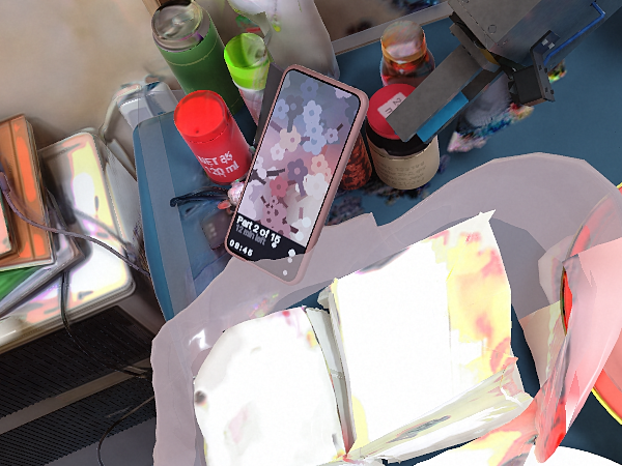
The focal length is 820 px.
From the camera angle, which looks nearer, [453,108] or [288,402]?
[288,402]

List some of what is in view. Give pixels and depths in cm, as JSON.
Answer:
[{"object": "smartphone", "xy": [286, 172], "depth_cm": 66.6}]

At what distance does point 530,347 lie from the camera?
0.660 metres

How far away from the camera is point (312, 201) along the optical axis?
25.85 inches

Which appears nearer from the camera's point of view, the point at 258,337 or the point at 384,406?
the point at 384,406

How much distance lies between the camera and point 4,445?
1.105 m

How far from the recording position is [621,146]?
0.718 m

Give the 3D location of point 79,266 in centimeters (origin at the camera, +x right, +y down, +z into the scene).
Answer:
(-25.1, 3.7, 89.9)

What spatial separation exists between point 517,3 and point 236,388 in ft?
1.037

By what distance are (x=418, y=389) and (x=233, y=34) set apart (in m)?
0.427

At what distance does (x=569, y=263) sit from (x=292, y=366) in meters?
0.200

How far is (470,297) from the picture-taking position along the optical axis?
0.556 metres

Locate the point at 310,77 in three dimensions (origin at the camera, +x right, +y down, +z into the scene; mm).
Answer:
(0, -124, 652)

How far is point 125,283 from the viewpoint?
881mm

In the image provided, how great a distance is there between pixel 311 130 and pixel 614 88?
29.5cm

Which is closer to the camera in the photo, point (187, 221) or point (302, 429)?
point (302, 429)

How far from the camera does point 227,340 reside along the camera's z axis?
597mm

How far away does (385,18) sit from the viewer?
0.847m
